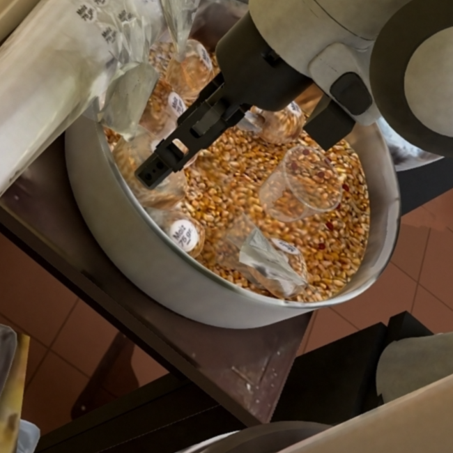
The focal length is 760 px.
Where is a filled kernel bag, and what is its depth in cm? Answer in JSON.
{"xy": [267, 263], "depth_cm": 68.3}
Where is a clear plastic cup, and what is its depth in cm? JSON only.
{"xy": [317, 183], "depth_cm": 83.6}
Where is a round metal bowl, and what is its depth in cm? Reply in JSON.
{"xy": [223, 299], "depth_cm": 70.6}
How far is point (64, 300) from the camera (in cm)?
157.5
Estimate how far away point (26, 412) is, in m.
1.432
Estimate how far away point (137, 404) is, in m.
0.916
